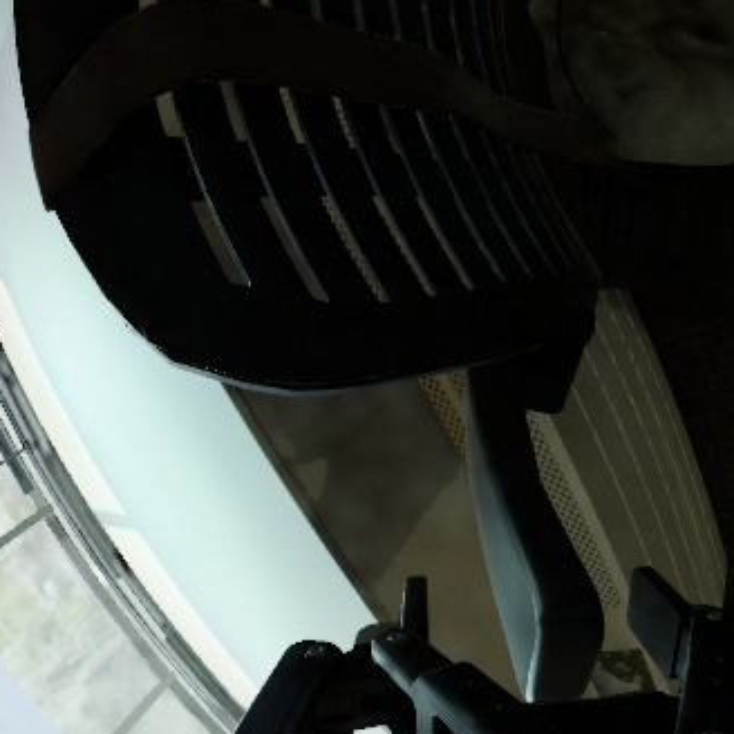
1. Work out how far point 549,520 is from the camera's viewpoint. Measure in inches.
~5.8 inches
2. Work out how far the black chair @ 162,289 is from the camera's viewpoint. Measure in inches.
~6.9 inches
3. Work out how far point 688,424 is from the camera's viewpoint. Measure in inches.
~32.8 inches
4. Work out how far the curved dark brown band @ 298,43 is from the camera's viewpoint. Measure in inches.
~6.9 inches
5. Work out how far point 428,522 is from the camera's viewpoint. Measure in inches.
~16.8 inches
